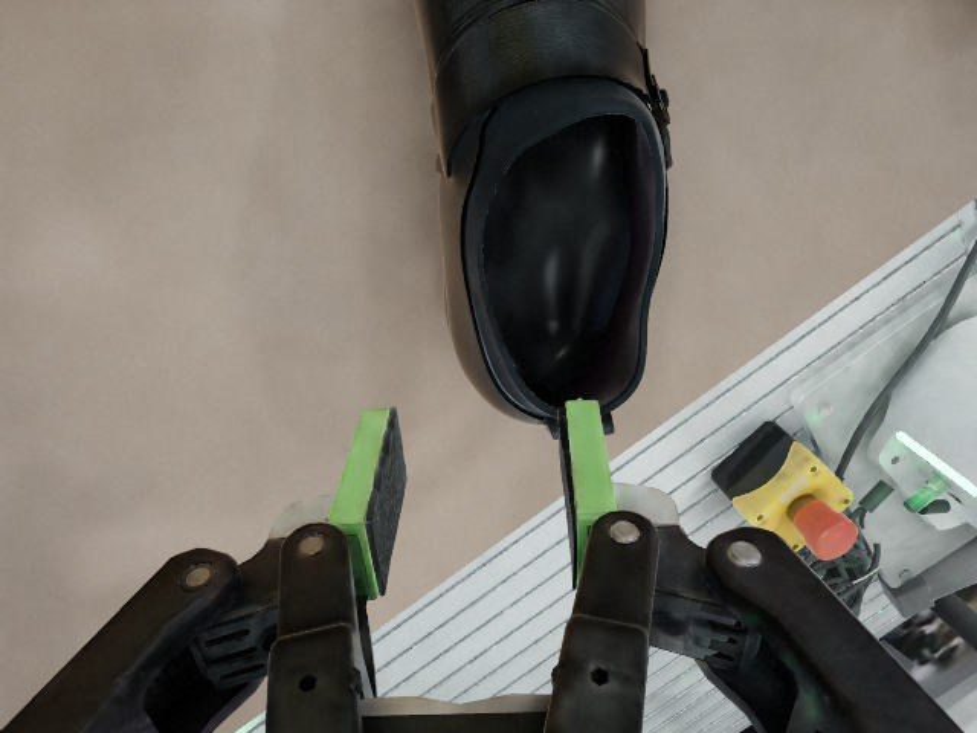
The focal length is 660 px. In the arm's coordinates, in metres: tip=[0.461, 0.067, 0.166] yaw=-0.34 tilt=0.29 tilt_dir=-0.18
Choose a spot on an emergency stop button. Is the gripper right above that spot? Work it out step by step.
Emergency stop button: pixel (785, 468)
Spot straight below the gripper: (397, 254)
Offset right in the picture ≈ 0.291 m
Offset up in the picture ≈ -0.252 m
Picture right, in the arm's axes = (cos(yaw), sin(yaw)) = (cos(-0.34), sin(-0.34)) = (0.943, -0.333)
Picture up, in the arm's axes = (-sin(yaw), cos(yaw)) = (0.333, 0.943)
Move = offset right · picture right + offset up · picture up = 0.291 · (0.943, -0.333) + (-0.252) · (0.333, 0.943) = (0.190, -0.335) m
Goal = tip + move = (0.461, 0.067) + (0.190, -0.335) = (0.651, -0.268) m
Length of the move = √(0.190² + (-0.335)²) = 0.385 m
Lined up (within 0.02 m)? 0.385 ≥ 0.02, so no
